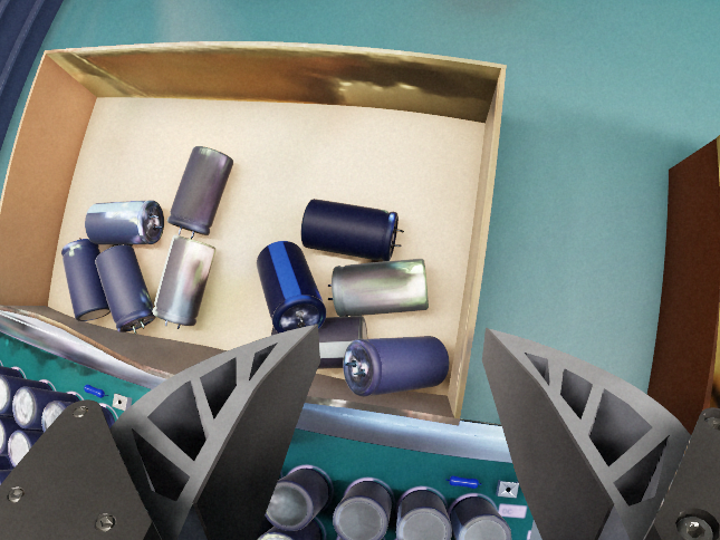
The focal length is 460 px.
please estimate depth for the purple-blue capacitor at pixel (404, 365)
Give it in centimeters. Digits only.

27.4

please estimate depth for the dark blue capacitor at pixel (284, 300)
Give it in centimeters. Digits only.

28.0

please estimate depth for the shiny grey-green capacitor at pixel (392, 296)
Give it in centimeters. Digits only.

29.8

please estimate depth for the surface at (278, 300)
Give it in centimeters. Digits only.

28.2

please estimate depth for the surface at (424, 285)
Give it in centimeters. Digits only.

29.4

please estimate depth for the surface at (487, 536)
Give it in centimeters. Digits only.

25.0

